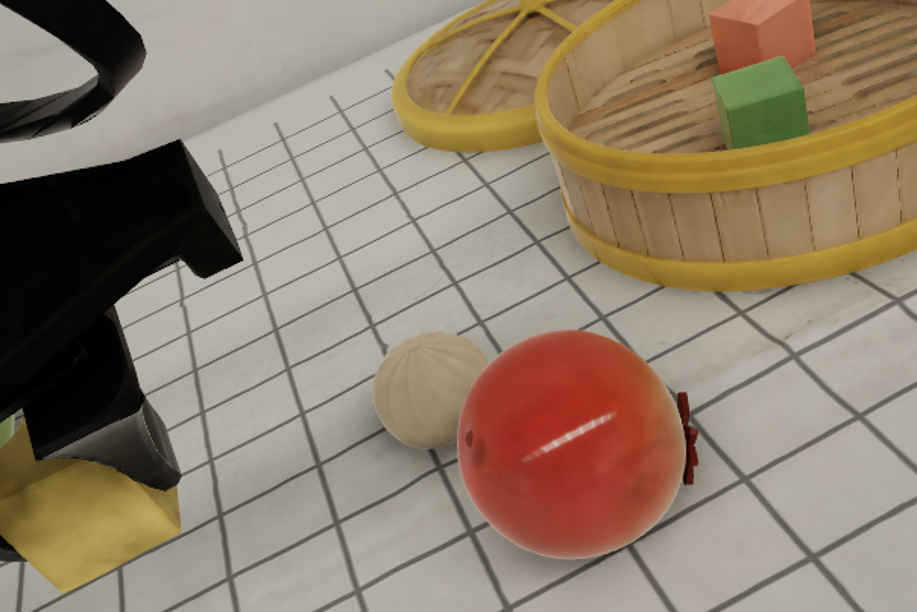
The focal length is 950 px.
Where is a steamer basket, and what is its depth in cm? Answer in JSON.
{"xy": [615, 137], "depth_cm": 49.2}
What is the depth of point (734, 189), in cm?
37.8
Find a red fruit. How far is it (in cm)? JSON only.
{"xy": [542, 410], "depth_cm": 29.4}
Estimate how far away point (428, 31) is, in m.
0.771
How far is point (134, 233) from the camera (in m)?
0.185
